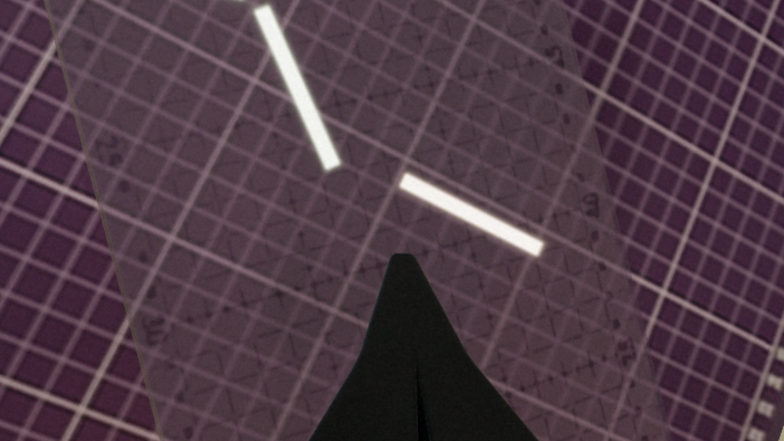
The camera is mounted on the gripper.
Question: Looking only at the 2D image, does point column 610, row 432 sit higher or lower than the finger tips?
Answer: lower

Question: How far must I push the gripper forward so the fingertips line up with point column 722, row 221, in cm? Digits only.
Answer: 5.1

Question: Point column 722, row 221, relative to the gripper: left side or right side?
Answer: right

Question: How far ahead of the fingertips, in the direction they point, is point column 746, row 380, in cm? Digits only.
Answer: 1.6

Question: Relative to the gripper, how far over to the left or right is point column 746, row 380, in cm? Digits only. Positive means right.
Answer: +12.4

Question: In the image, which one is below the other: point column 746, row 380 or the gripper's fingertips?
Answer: point column 746, row 380

